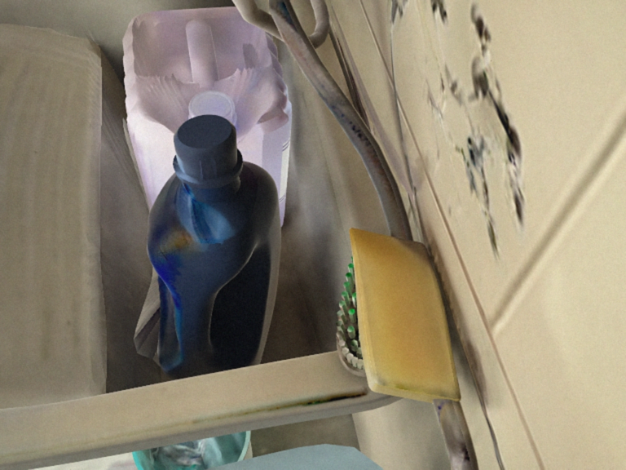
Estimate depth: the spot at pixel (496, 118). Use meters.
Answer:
Approx. 0.273 m.
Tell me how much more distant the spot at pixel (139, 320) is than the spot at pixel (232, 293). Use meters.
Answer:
Approx. 0.101 m.
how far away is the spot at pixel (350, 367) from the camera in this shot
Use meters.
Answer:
Approx. 0.416 m.
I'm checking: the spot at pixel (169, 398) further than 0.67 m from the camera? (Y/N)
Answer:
N.
